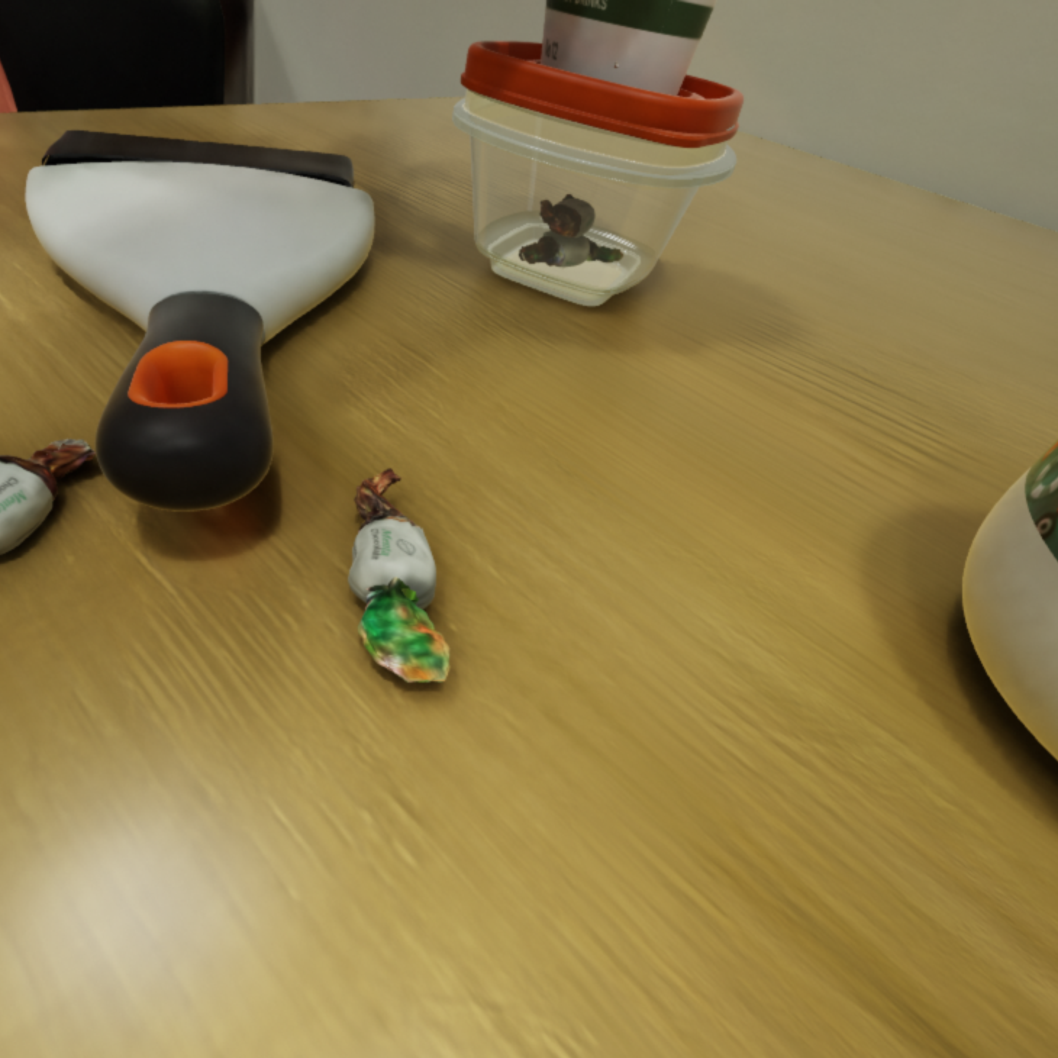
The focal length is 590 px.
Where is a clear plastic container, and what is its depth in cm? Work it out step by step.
Location: (570, 178)
Edge pixels: (562, 298), (596, 127)
Size in pixels = √((596 − 562)² + (298 − 127)²) = 174 px
Physical size ≈ 7.4 cm
Depth = focal length × physical size / size in pixels = 590 × 7.4 / 174 = 25.1 cm
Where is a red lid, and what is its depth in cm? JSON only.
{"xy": [690, 107], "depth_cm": 21.2}
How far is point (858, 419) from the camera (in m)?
0.25
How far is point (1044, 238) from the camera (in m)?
0.51
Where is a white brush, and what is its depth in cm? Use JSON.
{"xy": [189, 215], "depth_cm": 22.7}
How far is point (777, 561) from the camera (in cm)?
18.0
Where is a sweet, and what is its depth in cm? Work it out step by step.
Location: (399, 567)
Edge pixels: (350, 586), (436, 571)
Size in pixels = √((436 − 350)² + (586 − 571)²) = 87 px
Physical size ≈ 2.1 cm
Depth = focal length × physical size / size in pixels = 590 × 2.1 / 87 = 14.2 cm
